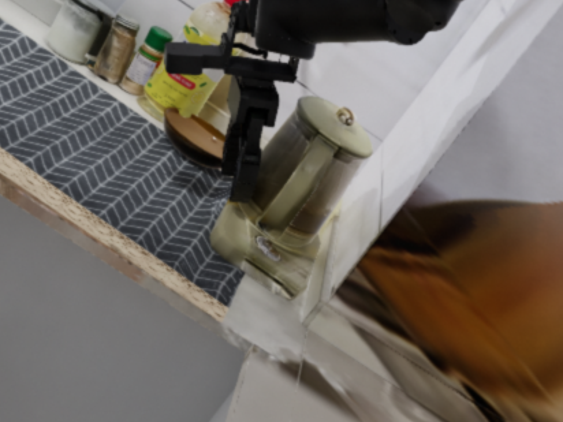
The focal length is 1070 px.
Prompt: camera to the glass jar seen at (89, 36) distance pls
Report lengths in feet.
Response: 5.4

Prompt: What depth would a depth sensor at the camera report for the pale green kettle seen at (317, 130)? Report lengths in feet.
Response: 4.7

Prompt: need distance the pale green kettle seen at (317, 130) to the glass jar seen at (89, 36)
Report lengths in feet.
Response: 1.5

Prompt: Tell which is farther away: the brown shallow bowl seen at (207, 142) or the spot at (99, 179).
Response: brown shallow bowl seen at (207, 142)

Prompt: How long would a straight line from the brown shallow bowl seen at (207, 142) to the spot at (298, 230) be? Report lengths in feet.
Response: 1.0

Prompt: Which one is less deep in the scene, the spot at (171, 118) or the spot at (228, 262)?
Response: spot at (228, 262)

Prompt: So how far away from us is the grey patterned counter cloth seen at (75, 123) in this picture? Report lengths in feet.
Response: 4.9

